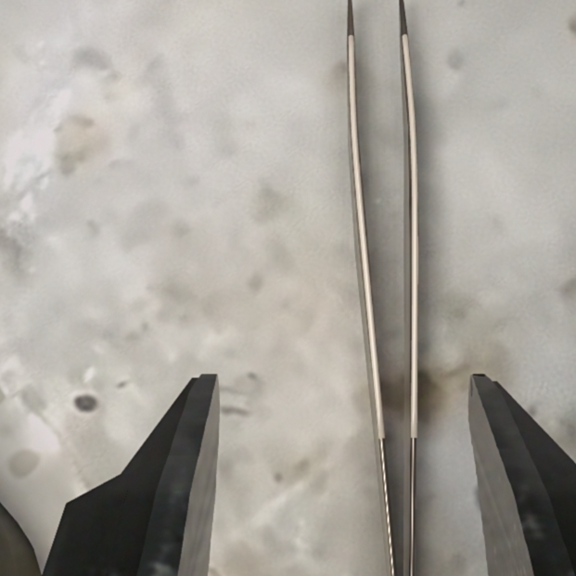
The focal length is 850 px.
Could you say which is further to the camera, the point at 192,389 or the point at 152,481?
the point at 192,389

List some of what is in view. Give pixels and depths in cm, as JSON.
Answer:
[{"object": "steel tweezers", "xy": [407, 112], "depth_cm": 18.0}]

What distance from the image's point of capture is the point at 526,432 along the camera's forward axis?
107 millimetres

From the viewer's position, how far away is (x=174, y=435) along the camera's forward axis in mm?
104

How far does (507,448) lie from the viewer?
0.102m

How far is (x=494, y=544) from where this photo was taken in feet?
0.336

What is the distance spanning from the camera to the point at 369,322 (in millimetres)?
166

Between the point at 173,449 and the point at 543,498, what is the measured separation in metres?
0.043

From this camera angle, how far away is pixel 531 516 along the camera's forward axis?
0.089 meters

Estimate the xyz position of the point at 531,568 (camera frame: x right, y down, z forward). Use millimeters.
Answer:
(24, 28, 83)

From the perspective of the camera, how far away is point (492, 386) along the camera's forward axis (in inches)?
4.68

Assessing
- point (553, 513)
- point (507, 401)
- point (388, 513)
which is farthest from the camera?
point (388, 513)

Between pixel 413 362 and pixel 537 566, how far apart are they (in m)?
0.082

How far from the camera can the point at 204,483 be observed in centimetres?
10.6

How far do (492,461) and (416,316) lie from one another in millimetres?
63

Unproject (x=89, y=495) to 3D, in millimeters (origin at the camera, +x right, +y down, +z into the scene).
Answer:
(-22, 23, 93)

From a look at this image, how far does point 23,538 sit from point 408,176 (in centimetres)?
10.6

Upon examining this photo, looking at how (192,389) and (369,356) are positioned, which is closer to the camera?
(192,389)
